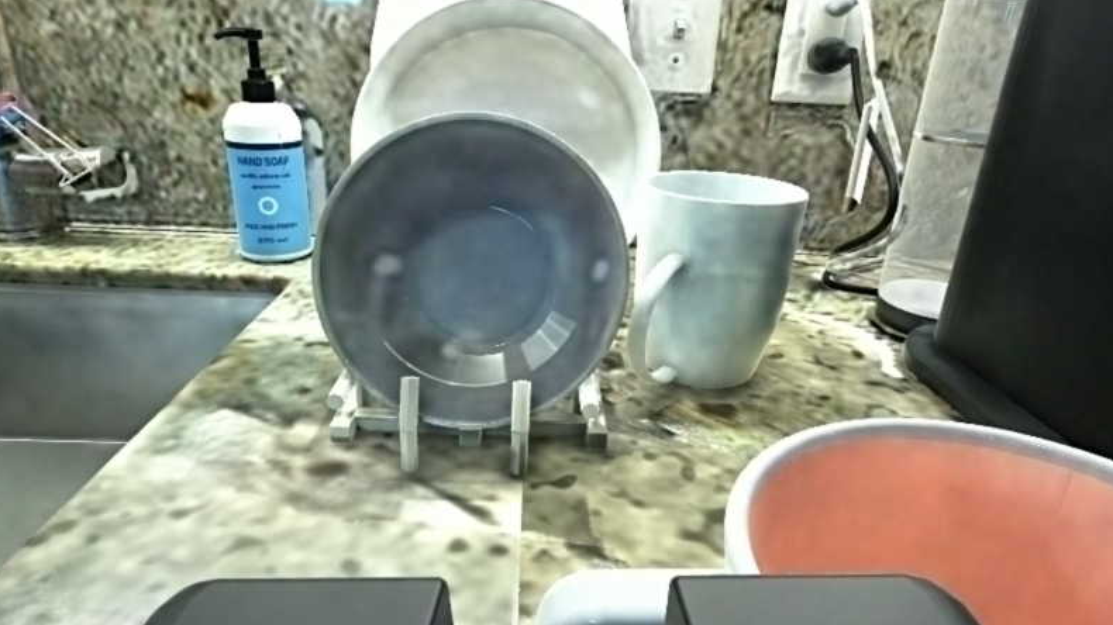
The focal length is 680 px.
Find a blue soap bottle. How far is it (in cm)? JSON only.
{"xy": [271, 228], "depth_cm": 56.8}
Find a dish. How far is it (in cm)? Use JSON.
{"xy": [428, 290], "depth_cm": 35.6}
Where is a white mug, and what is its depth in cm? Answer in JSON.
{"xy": [710, 223], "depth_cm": 35.0}
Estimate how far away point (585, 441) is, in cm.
34.1
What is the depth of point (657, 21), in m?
0.593
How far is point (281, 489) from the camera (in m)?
0.295
